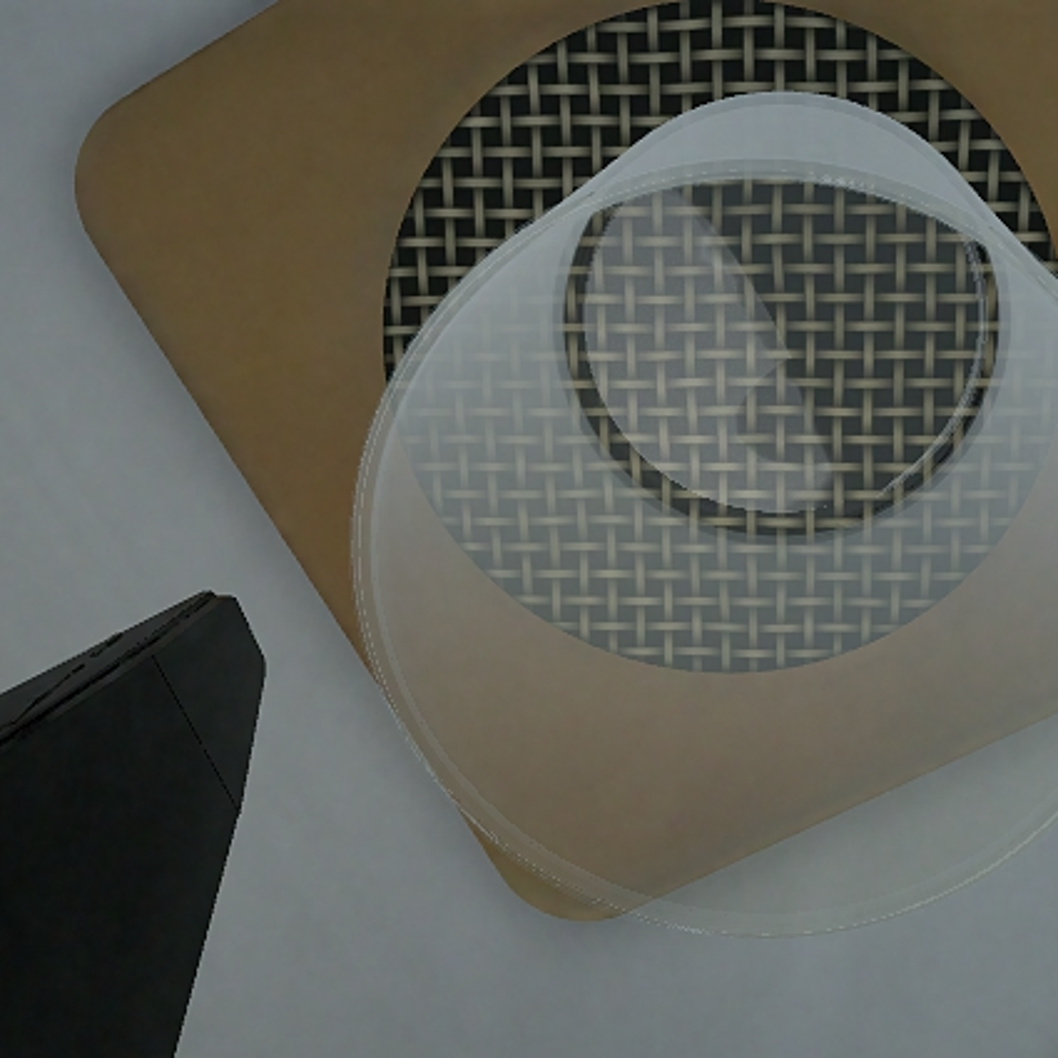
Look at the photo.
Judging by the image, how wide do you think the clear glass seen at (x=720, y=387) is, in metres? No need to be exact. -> 0.07m
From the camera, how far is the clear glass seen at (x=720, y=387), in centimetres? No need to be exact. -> 26cm
